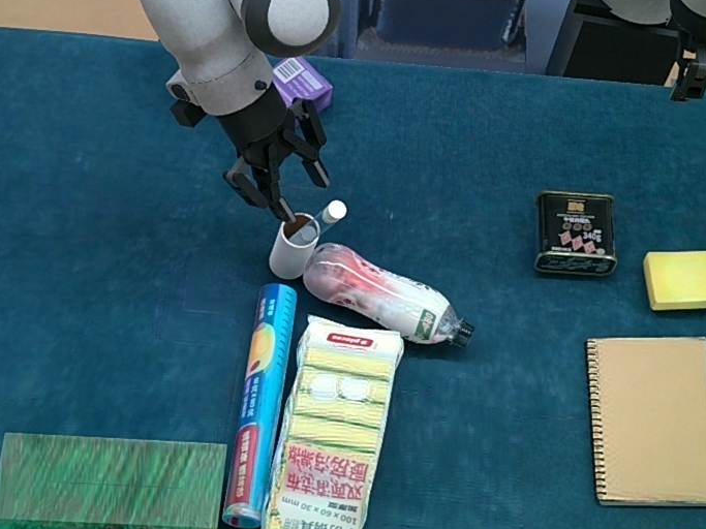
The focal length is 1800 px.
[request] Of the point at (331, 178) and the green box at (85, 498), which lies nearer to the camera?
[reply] the green box at (85, 498)
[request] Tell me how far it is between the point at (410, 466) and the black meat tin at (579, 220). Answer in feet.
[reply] 1.2 ft
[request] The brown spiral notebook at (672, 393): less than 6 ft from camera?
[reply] no
